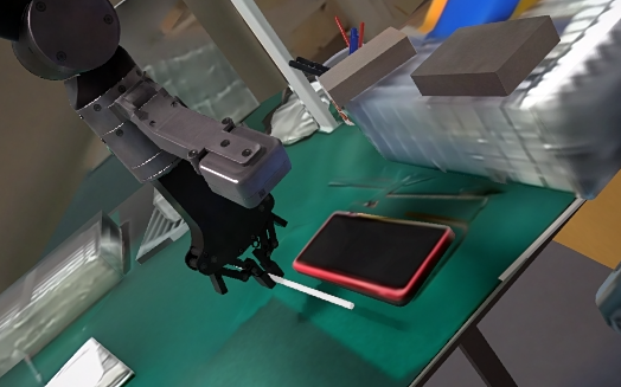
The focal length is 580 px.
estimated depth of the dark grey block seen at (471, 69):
45.4 cm
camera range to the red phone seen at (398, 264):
49.3 cm
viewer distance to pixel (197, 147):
35.8 cm
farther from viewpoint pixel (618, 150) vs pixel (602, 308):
pixel (602, 308)
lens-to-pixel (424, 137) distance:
55.3 cm
